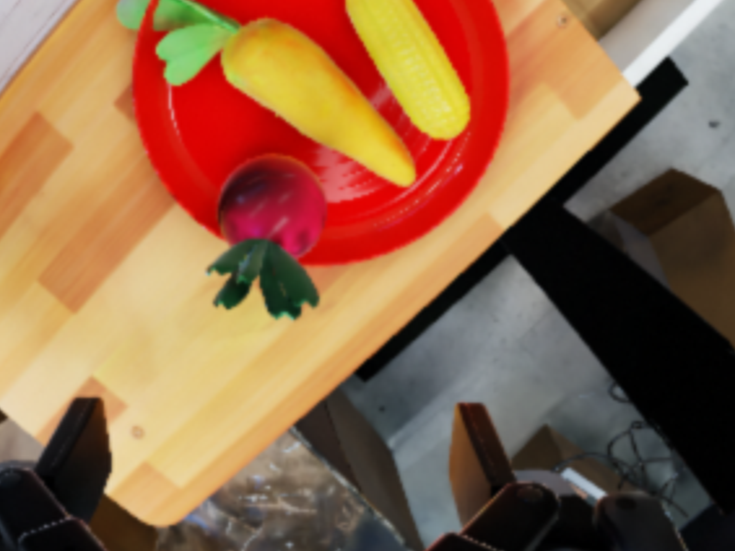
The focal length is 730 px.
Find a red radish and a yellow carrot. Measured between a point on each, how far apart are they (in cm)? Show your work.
Red radish: pixel (266, 224), depth: about 32.5 cm
Yellow carrot: pixel (292, 76), depth: about 31.7 cm
Gap across the image: about 6.7 cm
Depth gap = 32.5 - 31.7 = 0.8 cm
Straight-line distance = sqrt(gap across the image^2 + depth gap^2) = sqrt(6.7^2 + 0.8^2) = 6.7 cm
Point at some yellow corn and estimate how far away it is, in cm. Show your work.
Location: (442, 105)
Edge pixels: (379, 68), (433, 35)
Apparent span = sqrt((433 - 379)^2 + (68 - 35)^2) = 63 px
Physical span: about 3.0 cm
Distance from the camera = focal length * physical span / apparent span = 730 * 3.0 / 63 = 34.8 cm
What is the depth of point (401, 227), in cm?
37.2
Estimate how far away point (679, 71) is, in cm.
86.4
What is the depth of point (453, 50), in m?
0.351
